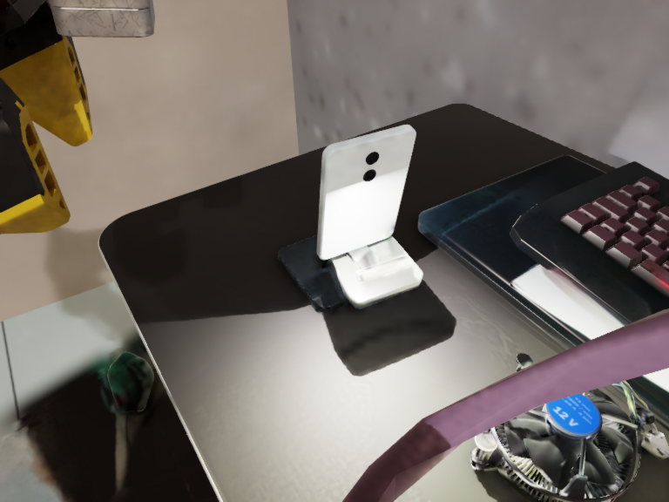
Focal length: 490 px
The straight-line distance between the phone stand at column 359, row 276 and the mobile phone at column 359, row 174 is nine centimetres.
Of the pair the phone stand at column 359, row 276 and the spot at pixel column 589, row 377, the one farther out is the phone stand at column 359, row 276.
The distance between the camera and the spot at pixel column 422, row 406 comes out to thirty-eight centimetres.
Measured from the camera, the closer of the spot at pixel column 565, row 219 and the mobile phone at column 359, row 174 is the mobile phone at column 359, row 174.
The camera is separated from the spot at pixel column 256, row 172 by sixty-six centimetres.
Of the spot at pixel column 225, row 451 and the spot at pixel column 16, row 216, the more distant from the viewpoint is the spot at pixel column 225, row 451.
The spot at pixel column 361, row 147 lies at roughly thirty-three centimetres from the camera.
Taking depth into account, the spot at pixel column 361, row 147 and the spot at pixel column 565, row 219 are twenty-two centimetres apart.
